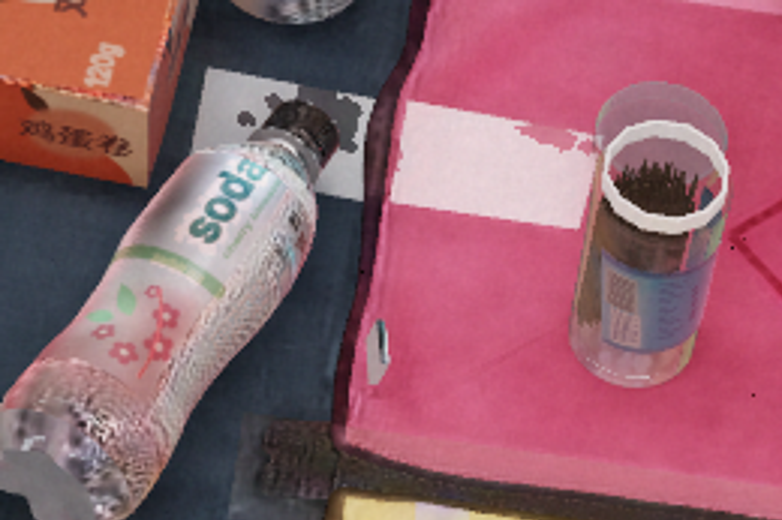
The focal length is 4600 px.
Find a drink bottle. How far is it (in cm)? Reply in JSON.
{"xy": [130, 413], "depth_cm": 171.8}
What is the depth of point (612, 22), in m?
1.928
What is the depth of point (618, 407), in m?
1.821
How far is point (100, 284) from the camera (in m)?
1.764
